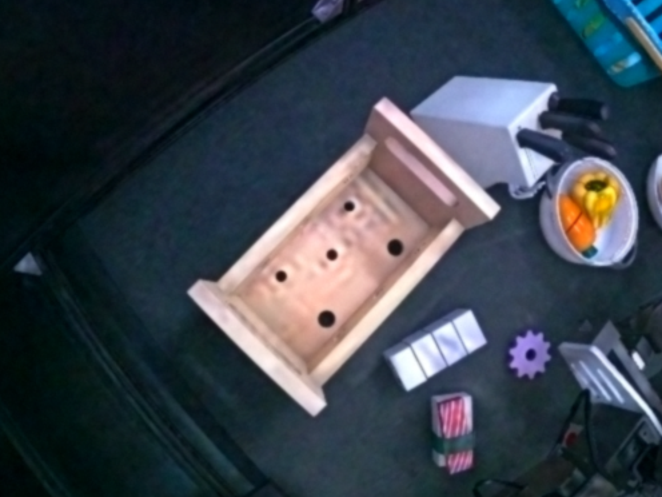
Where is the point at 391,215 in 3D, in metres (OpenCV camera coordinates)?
(0.060, -0.032, 0.431)

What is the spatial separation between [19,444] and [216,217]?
13.59 inches

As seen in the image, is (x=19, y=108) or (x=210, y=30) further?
(x=210, y=30)

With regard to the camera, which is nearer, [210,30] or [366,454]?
[210,30]

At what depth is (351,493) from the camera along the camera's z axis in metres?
0.411

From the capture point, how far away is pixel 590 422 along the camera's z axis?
198mm

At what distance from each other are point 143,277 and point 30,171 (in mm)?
155

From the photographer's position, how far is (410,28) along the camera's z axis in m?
0.466

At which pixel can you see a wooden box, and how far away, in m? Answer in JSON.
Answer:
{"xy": [379, 177], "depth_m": 0.431}

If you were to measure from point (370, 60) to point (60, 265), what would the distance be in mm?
408

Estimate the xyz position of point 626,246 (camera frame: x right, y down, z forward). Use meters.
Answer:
(0.323, 0.002, 0.406)

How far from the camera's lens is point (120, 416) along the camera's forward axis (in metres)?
0.402

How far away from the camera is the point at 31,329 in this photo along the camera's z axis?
0.402m

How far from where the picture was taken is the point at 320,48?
454mm

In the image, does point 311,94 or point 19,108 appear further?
point 311,94

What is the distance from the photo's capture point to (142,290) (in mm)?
415

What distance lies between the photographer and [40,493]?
36.3 centimetres

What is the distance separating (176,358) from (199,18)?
0.317m

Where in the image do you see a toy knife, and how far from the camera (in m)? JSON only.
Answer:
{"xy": [542, 142], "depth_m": 0.293}
